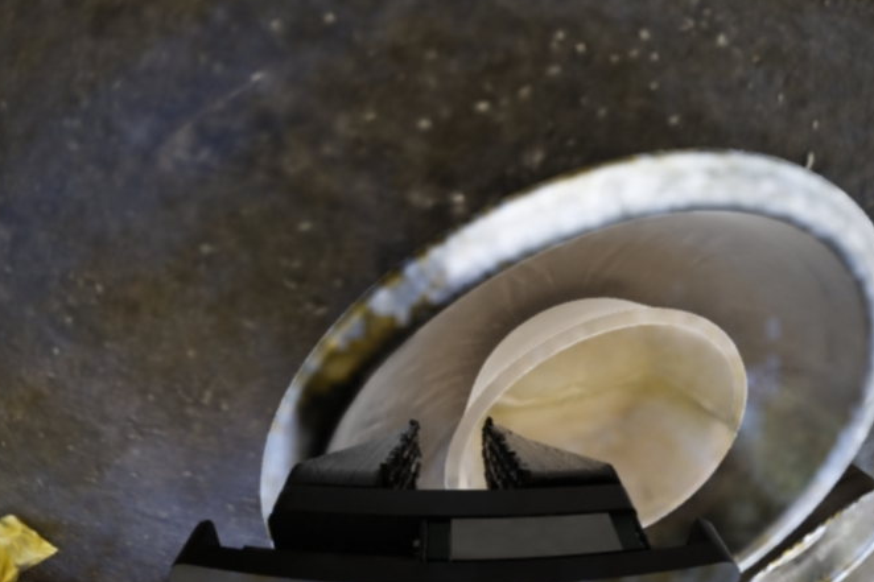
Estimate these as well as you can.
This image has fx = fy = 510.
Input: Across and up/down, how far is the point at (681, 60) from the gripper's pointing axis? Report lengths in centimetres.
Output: Right by 7.8 centimeters, up by 13.4 centimeters
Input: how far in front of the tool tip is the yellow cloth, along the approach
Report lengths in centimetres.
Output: 1.9 centimeters
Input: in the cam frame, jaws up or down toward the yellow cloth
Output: Down
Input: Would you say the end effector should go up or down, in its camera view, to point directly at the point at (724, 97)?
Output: Up
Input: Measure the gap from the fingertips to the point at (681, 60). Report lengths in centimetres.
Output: 15.5 centimeters
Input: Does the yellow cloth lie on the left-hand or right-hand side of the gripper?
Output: Left
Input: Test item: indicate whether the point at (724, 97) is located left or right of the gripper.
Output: Right
